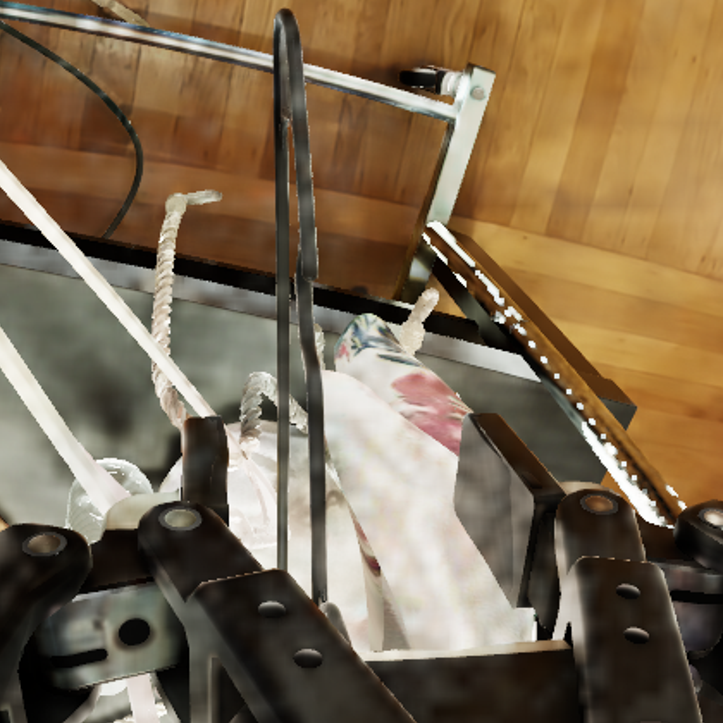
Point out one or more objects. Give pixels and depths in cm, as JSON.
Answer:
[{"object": "black coat hanger", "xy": [295, 114], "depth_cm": 31.5}]

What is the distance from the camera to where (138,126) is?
961mm

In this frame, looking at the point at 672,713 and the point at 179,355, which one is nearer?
the point at 672,713

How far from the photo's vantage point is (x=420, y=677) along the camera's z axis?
95 mm

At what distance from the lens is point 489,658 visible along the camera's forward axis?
0.099m

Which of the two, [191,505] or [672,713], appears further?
[191,505]

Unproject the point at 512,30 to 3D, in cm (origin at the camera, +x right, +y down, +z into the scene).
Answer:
(18.9, -39.2, 100.4)

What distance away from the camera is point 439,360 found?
64.8 cm

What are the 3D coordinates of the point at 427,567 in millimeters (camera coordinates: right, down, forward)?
(23, 67, 287)

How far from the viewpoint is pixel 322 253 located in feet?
3.527

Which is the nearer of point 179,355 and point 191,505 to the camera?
point 191,505

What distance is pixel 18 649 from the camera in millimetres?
94

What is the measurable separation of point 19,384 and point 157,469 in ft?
1.330

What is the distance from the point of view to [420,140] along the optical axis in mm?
1040

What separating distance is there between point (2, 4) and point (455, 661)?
84.7cm

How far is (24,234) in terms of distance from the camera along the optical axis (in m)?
0.774

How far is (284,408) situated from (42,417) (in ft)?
0.576

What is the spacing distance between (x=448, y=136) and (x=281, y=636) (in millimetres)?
878
